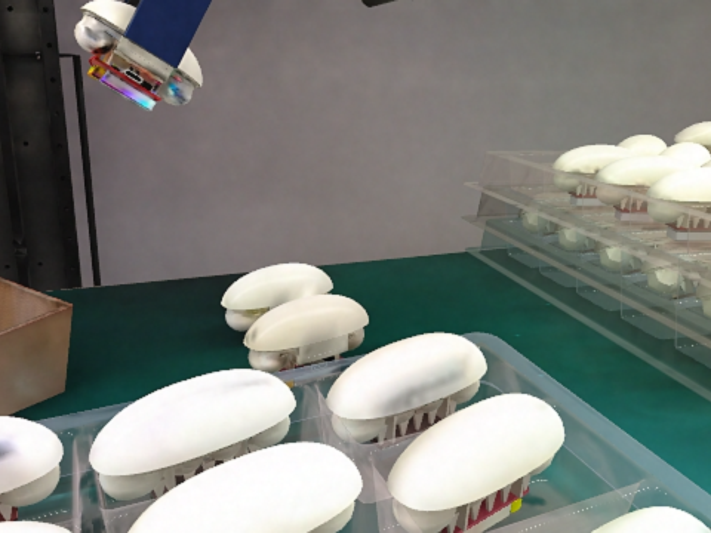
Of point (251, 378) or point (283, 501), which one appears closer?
point (283, 501)

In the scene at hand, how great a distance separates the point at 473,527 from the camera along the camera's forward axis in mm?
190

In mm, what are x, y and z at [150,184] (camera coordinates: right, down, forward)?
(-345, -138, 1115)

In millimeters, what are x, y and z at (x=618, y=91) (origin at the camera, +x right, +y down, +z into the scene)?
(561, -375, 1438)

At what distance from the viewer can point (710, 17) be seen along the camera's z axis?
147.5cm

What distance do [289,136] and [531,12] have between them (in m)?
0.538

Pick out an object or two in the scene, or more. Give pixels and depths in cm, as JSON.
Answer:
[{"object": "case", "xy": [461, 456], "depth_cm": 17.2}, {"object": "oval shell", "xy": [322, 317], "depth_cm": 29.1}]

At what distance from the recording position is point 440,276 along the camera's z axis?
0.457 meters

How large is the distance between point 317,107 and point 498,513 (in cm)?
106.0

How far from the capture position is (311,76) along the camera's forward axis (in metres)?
1.168

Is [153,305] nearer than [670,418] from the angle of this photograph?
No

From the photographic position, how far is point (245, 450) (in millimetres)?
202

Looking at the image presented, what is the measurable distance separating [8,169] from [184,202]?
35.7cm

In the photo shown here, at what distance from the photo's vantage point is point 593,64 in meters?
1.392

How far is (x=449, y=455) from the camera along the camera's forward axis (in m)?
0.172

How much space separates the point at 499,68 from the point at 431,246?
1.221ft

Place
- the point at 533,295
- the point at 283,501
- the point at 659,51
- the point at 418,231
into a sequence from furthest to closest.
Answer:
the point at 659,51 > the point at 418,231 > the point at 533,295 > the point at 283,501

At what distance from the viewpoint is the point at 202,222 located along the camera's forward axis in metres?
1.169
